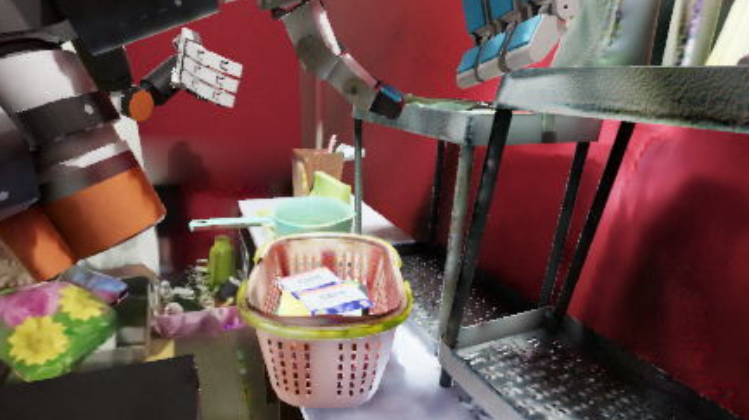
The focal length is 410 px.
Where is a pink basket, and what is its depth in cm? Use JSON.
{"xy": [320, 394], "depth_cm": 46.4}
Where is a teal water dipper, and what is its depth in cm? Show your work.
Pixel: (329, 210)
Edge pixels: (190, 224), (354, 212)
Size in pixels = √((354 - 190)² + (224 - 212)²) = 164 px
Real size ≈ 28.9 cm
Distance = focal length · real size / size in pixels = 410 · 28.9 / 164 = 72.2 cm
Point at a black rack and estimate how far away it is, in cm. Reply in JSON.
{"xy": [640, 94], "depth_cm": 26.5}
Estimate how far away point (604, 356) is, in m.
0.516
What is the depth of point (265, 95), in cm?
198.2
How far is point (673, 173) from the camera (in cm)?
45.9
